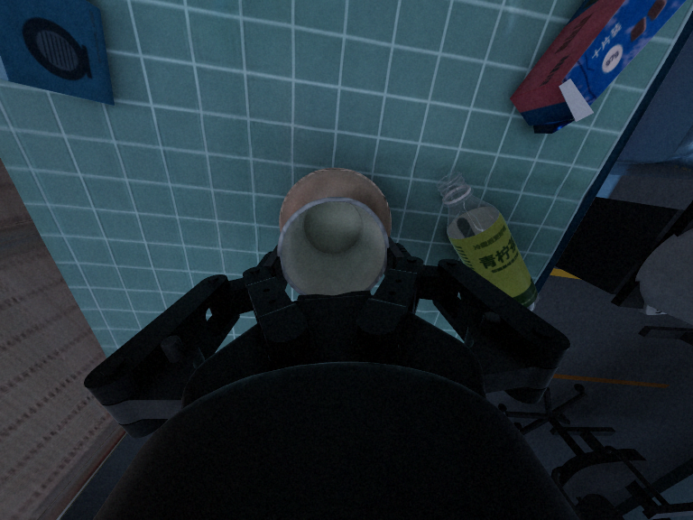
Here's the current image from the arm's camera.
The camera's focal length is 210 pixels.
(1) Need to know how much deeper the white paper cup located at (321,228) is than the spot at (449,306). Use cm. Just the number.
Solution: 9.6
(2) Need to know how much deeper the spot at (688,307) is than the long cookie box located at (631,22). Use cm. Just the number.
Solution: 13.3
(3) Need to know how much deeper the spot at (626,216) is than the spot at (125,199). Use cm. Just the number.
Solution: 8.8
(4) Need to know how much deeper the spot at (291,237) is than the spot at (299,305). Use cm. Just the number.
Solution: 6.5
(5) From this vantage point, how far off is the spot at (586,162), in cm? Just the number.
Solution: 25.7
